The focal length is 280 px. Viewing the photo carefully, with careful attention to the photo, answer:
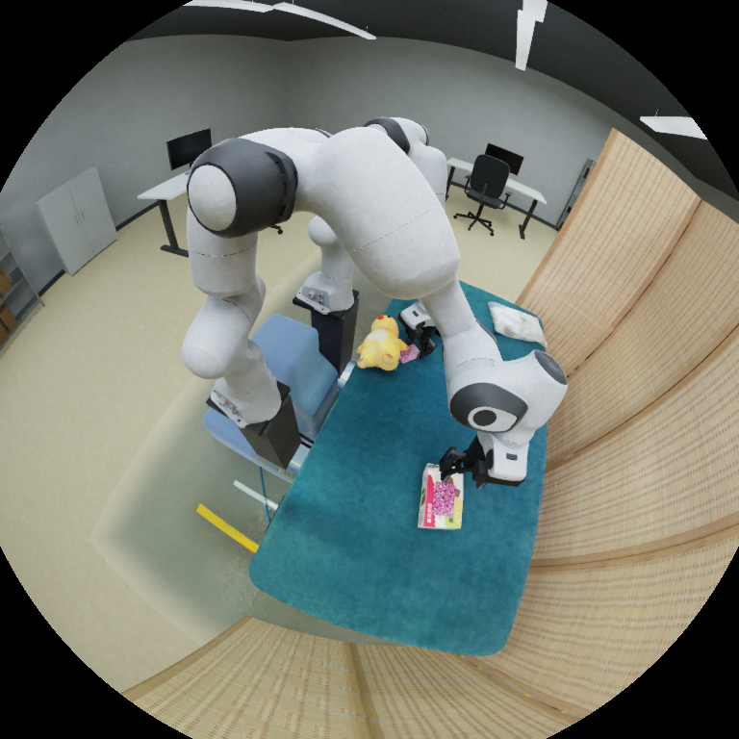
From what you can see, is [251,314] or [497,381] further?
[251,314]

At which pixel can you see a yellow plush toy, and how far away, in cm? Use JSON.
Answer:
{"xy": [385, 336], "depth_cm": 84.4}

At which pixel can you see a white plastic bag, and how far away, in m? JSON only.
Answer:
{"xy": [513, 319], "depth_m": 1.094}

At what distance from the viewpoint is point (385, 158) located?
19.2 centimetres

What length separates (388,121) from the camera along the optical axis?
1.416 ft

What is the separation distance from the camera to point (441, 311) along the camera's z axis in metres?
0.392

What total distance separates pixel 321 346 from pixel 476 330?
871 mm

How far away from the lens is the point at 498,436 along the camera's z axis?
40.1 centimetres

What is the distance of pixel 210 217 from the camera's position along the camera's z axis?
200mm

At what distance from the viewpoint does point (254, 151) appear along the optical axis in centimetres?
17.2

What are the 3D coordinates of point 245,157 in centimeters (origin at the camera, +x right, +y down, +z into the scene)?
(-10.1, -17.3, 16.9)

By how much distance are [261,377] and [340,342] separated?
1.752 ft

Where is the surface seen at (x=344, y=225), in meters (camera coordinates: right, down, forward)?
(-0.023, -0.129, 0.231)

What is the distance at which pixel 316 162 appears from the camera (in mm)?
198

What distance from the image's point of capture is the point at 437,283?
265mm

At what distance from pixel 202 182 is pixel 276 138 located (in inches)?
3.24

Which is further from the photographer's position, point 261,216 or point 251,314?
point 251,314

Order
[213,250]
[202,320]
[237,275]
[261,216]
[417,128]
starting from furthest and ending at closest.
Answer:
[417,128] > [202,320] > [237,275] > [213,250] > [261,216]

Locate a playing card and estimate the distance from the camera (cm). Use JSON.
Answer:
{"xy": [439, 503], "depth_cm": 63.2}

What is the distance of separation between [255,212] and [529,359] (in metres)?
0.367
